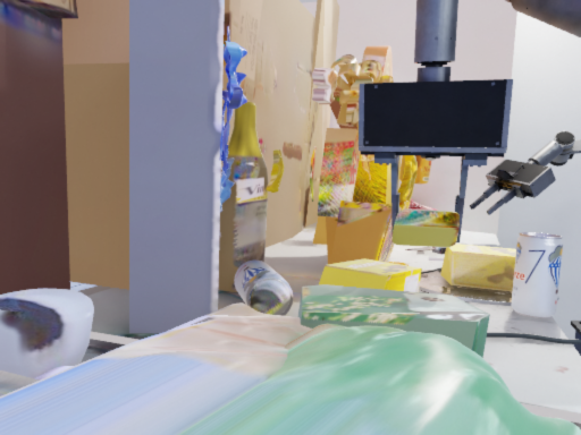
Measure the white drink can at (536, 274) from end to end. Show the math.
True size ~ 12.5 cm
Edge pixels: (533, 317), (540, 233)
Apparent size = sqrt((540 - 533)**2 + (317 - 233)**2) = 84 px
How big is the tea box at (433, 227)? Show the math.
True size ~ 6.8 cm
Edge pixels: (394, 226), (458, 229)
Apparent size = sqrt((458 - 394)**2 + (229 - 226)**2) = 64 px
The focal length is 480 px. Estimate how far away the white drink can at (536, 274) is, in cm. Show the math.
Depth = focal length * true size / apparent size = 480 * 12.5 / 84 = 71.4 cm
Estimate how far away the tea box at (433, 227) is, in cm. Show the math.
Depth = focal length * true size / apparent size = 480 * 6.8 / 64 = 51.0 cm
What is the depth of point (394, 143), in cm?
55.0
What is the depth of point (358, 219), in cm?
81.3
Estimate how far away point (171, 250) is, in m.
0.52
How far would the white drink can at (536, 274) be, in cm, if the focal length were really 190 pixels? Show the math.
Depth = focal length * true size / apparent size = 190 * 12.5 / 84 = 28.3 cm
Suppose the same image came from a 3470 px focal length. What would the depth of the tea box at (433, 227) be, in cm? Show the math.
Depth = focal length * true size / apparent size = 3470 * 6.8 / 64 = 368.7 cm
